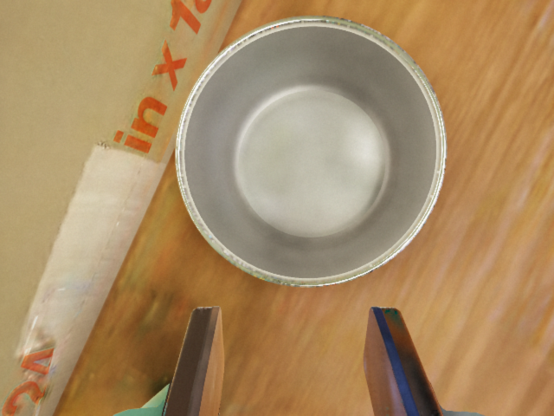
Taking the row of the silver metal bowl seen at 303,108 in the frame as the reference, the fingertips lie below it.
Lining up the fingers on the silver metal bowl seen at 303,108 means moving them 1.0 centimetres right and 3.0 centimetres up.
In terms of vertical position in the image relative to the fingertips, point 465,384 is further down.
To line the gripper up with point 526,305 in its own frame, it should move 12.7 centimetres right and 6.0 centimetres down.
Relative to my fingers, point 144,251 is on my left.
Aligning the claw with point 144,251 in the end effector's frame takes 8.5 centimetres left and 5.1 centimetres down.
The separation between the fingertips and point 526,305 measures 16.1 centimetres.
